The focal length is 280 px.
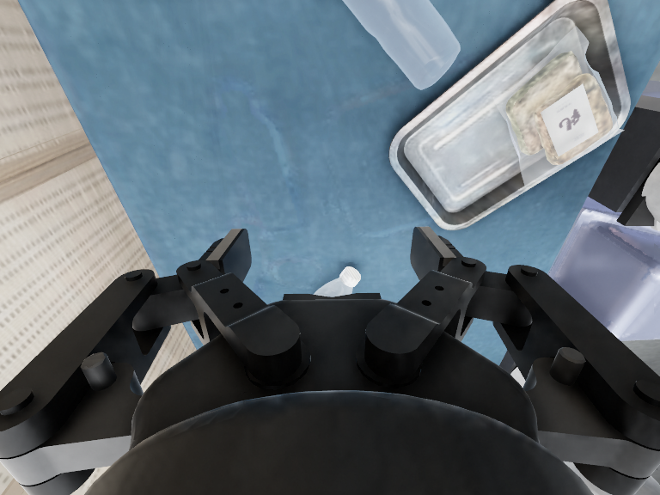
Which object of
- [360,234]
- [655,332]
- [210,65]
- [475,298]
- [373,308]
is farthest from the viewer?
[655,332]

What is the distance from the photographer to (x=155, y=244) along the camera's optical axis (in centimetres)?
46.9

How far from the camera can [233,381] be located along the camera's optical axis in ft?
0.200

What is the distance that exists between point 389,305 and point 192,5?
0.382 m

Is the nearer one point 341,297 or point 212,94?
point 341,297

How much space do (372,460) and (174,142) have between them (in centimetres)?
43.8

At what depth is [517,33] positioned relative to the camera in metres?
0.298

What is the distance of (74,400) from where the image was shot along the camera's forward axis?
62mm

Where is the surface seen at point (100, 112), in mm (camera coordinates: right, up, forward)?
(-284, 168, 353)

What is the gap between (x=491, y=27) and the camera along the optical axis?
1.014 ft

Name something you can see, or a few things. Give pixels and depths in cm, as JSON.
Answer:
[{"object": "food package", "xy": [558, 95], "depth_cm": 30.7}, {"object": "clear bottle", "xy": [403, 40], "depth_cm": 27.3}]

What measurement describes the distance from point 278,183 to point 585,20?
0.390 meters

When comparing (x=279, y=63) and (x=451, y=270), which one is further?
(x=279, y=63)

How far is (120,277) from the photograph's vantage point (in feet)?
0.324

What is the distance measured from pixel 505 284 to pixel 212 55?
1.224 feet

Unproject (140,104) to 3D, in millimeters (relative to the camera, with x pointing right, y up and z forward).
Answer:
(-232, 175, 349)

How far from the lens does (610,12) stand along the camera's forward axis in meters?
0.289

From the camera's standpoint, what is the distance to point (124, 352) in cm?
8.0
